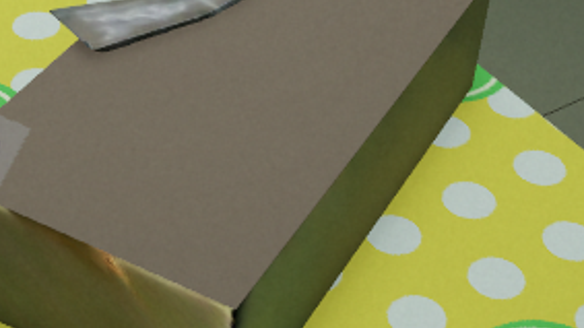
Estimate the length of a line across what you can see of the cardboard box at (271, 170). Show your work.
Actual size ≈ 14.4 cm
Edge pixels: (103, 51), (366, 237)
Size in pixels = √((366 - 103)² + (237 - 51)²) = 322 px
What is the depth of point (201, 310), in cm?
48.7
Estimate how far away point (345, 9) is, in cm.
62.1
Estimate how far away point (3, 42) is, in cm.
71.0
